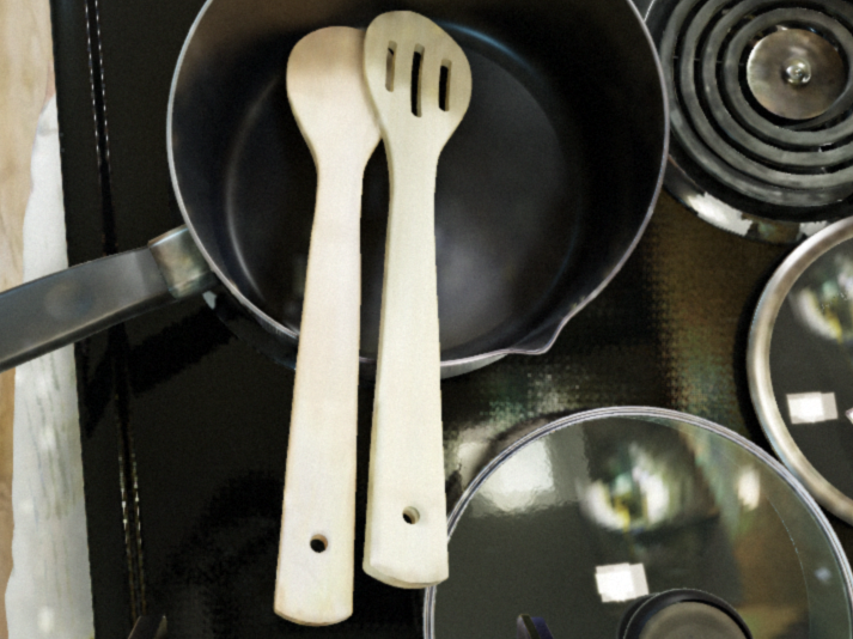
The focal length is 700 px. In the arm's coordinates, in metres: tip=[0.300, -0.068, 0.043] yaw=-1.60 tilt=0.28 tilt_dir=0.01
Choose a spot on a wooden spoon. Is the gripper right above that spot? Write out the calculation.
Wooden spoon: at (424, 552)
Where the gripper would land: (345, 587)
Gap right in the picture ≈ 0.025 m
Gap up in the picture ≈ 0.012 m
Picture right, in the arm's axes = (cos(yaw), sin(yaw)) = (cos(-1.60), sin(-1.60)) = (-0.029, -1.000)
Picture up, in the arm's axes = (-sin(yaw), cos(yaw)) = (1.000, -0.029)
Move = gap right × picture right + gap up × picture up = 0.025 × (-0.029, -1.000) + 0.012 × (1.000, -0.029) = (0.011, -0.025) m
New position = tip + move = (0.300, -0.068) + (0.011, -0.025) = (0.311, -0.093) m
Length of the move = √(0.011² + (-0.025)²) = 0.027 m
Lined up (within 0.02 m)? 0.027 ≥ 0.02, so no
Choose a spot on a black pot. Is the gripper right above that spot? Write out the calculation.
Black pot: at (556, 55)
Where the gripper would land: (345, 587)
Gap right in the picture ≈ 0.106 m
Gap up in the picture ≈ 0.237 m
Picture right, in the arm's axes = (cos(yaw), sin(yaw)) = (cos(-1.60), sin(-1.60)) = (-0.029, -1.000)
Picture up, in the arm's axes = (-sin(yaw), cos(yaw)) = (1.000, -0.029)
Move = gap right × picture right + gap up × picture up = 0.106 × (-0.029, -1.000) + 0.237 × (1.000, -0.029) = (0.234, -0.113) m
New position = tip + move = (0.300, -0.068) + (0.234, -0.113) = (0.534, -0.181) m
Length of the move = √(0.234² + (-0.113)²) = 0.260 m
Lined up (within 0.02 m)? 0.260 ≥ 0.02, so no
